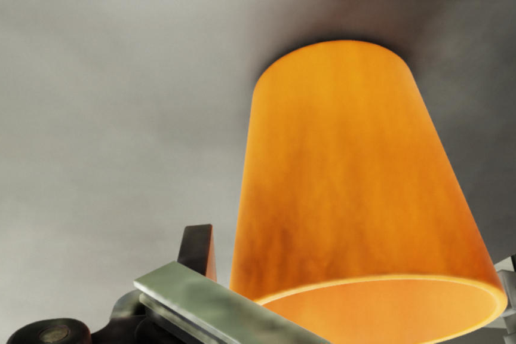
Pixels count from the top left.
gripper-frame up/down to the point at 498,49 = Up 2 in
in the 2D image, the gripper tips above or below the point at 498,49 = Below
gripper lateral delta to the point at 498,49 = Right 2 in
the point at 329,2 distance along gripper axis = 1 in
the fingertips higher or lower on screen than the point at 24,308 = Higher
